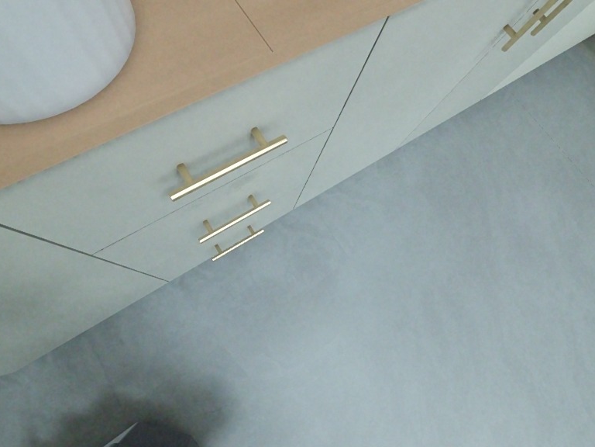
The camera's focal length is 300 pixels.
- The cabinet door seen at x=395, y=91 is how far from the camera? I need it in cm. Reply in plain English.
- Somewhere near 52.7cm.
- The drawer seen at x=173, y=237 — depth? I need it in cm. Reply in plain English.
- Somewhere near 51.3cm.
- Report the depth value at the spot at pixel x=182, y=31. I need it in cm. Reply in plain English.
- Roughly 21.7cm from the viewpoint.
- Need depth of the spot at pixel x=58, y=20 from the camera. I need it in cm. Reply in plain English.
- Somewhere near 14.7cm.
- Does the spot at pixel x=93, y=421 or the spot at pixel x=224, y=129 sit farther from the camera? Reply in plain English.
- the spot at pixel x=93, y=421
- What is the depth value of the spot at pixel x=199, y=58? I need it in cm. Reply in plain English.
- 21.3cm from the camera.
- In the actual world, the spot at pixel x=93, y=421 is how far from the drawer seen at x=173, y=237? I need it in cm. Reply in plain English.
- That's roughly 66.1cm.
